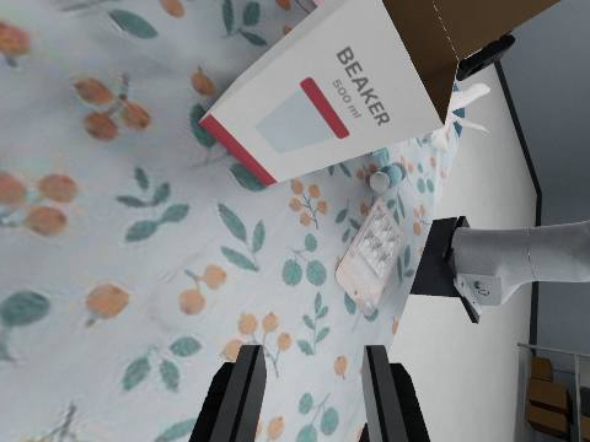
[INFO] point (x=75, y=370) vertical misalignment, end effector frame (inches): down 3.5
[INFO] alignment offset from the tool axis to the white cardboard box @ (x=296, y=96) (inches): left 0.7; up 3.1
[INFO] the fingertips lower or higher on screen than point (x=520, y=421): higher
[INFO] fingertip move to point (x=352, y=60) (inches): right 0.8; up 4.0; forward 5.4
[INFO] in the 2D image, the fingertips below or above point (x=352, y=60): below
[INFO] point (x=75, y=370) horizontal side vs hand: left
